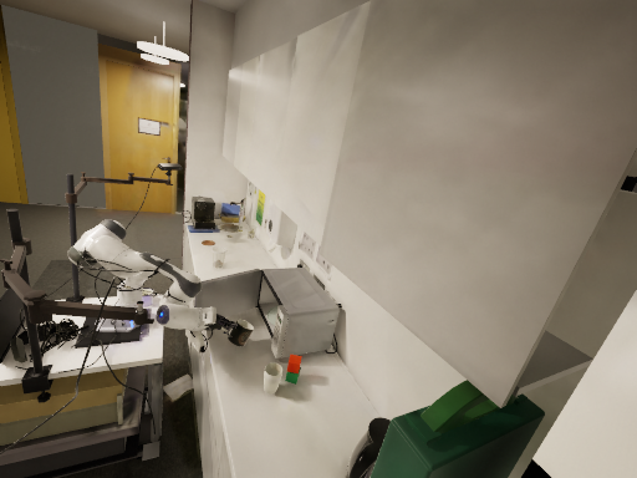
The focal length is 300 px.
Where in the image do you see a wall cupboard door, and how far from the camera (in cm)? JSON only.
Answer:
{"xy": [259, 156], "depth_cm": 171.1}

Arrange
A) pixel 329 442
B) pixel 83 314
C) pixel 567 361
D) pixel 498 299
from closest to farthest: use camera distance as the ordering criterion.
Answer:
pixel 498 299, pixel 567 361, pixel 83 314, pixel 329 442

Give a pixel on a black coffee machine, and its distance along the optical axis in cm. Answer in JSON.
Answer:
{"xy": [198, 212], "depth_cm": 268.3}

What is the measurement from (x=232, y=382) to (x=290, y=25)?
1.611 metres

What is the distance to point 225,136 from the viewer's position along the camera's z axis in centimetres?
265.4

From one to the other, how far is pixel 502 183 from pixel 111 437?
2083 millimetres

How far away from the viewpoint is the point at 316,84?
1.073 metres

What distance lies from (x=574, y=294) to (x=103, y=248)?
141.2 centimetres

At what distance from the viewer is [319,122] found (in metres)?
1.052

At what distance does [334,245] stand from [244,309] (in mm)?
945

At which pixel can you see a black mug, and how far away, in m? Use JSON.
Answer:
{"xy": [240, 340], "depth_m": 1.344}

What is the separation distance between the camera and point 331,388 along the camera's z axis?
49.77 inches

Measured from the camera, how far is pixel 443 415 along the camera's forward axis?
0.517 meters

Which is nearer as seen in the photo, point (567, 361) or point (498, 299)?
point (498, 299)

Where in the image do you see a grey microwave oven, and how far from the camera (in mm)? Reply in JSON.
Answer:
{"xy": [300, 308], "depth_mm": 1336}

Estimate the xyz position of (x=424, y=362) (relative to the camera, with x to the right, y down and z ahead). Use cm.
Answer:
(35.4, 41.2, 98.6)

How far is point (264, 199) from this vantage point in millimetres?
2551

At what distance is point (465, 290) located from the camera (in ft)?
1.745

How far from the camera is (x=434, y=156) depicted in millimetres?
583

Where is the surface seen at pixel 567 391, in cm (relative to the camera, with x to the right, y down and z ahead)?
(53.9, 32.9, 64.0)

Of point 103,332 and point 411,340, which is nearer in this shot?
point 411,340
